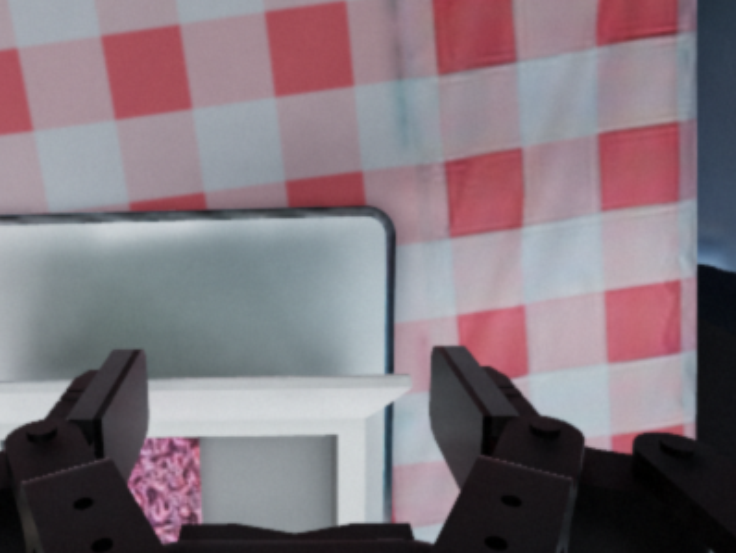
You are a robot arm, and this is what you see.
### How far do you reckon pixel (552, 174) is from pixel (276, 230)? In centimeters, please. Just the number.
14.1

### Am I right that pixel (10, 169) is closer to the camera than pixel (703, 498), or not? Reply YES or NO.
NO

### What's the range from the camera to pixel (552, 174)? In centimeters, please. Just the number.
33.8

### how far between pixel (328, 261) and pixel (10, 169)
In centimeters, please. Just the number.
16.8

